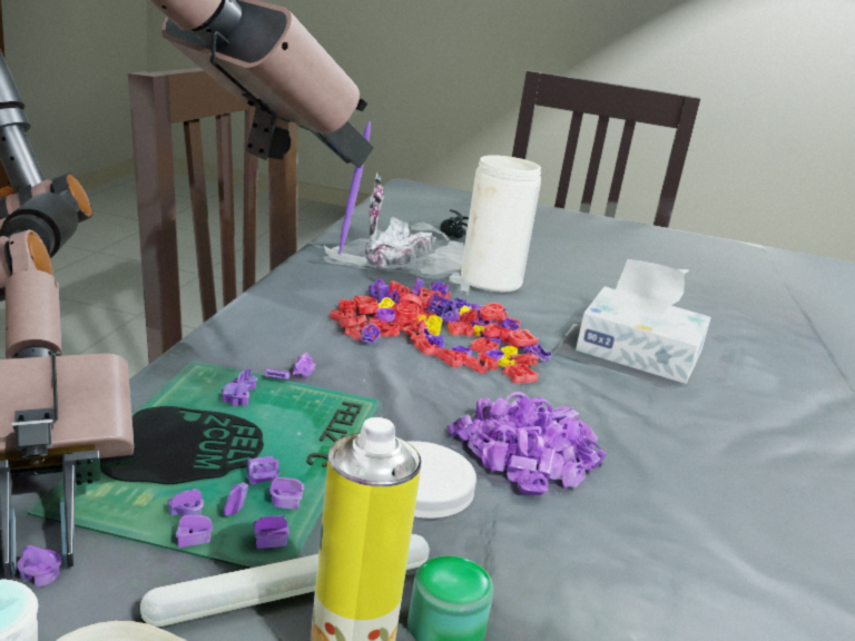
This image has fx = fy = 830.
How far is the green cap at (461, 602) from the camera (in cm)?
59.9
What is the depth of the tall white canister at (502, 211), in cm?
130.0
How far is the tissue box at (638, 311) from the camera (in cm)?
109.2
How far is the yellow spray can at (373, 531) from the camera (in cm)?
52.2
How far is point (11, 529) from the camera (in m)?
0.604
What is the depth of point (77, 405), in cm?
66.6
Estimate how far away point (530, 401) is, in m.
0.867
